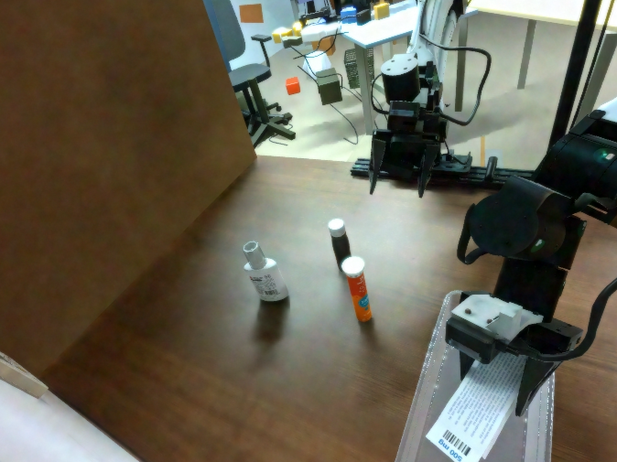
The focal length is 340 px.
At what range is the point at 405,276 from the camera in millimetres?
642

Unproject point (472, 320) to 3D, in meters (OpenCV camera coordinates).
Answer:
(0.148, 0.080, 0.301)

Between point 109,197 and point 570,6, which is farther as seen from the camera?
point 570,6

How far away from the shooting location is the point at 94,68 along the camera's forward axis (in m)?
0.645

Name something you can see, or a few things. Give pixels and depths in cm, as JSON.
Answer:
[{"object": "black bottle", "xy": [339, 249], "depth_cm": 63.9}, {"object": "white bottle", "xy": [275, 284], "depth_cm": 63.7}, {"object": "orange tube", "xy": [357, 281], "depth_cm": 51.8}]

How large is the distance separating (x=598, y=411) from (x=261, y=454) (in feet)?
1.465

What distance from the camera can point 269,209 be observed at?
2.957 ft

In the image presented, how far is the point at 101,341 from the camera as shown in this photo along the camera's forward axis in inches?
27.72

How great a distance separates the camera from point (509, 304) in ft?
0.927

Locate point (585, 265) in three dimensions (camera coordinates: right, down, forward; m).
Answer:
(0.479, 0.059, 0.570)

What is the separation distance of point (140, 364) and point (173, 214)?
378mm

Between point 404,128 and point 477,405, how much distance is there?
14.20 inches

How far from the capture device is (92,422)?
0.581 metres

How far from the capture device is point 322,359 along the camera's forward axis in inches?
22.13

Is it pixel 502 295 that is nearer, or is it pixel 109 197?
pixel 502 295

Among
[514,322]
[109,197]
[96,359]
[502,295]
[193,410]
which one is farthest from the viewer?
[109,197]

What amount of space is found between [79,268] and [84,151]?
0.780ft

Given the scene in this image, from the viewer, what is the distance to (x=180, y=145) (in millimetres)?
854
